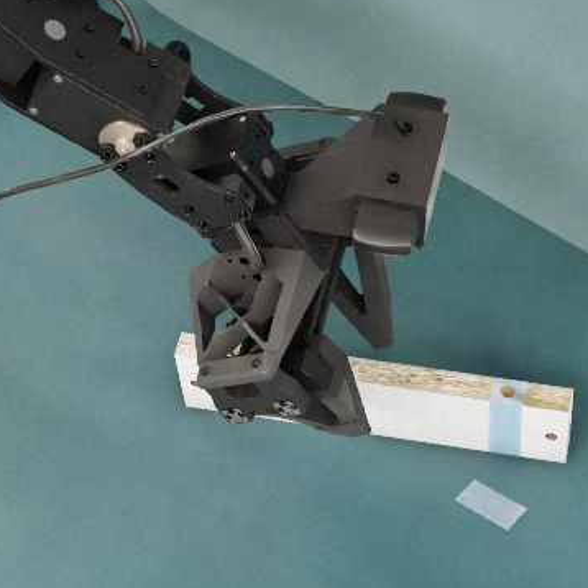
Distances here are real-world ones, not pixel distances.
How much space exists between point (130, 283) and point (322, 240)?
27.4 centimetres

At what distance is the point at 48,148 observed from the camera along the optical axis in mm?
1230

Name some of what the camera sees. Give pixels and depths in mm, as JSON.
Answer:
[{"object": "wooden board", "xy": [401, 408], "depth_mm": 1058}]

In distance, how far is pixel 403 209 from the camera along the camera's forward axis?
84.4 centimetres

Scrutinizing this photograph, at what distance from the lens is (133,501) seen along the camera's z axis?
1.073 m

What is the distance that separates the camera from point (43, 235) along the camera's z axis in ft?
3.901

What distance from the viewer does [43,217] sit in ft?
3.929

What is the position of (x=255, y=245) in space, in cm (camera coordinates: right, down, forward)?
(-1.8, -2.3, 91.6)

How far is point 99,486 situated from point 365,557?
157 mm

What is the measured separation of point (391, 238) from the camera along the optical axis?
83.9cm

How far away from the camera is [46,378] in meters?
1.126

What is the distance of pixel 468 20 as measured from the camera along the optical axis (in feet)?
3.611

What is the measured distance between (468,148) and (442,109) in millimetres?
294

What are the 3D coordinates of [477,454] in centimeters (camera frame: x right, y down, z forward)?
(10.3, 9.0, 107.4)

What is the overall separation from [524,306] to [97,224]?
269mm
